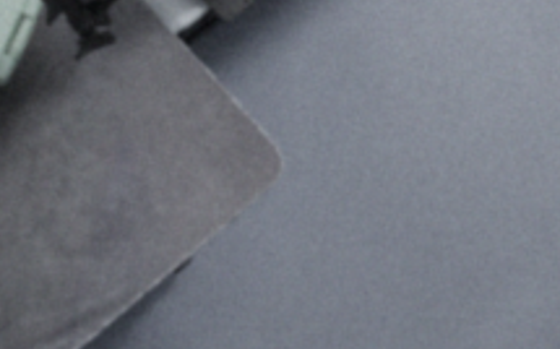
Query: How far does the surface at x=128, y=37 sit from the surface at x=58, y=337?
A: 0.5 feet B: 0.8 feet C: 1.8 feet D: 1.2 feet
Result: C
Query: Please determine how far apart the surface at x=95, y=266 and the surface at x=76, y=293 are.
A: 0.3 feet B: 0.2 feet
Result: B
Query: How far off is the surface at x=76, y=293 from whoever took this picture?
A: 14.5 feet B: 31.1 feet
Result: A
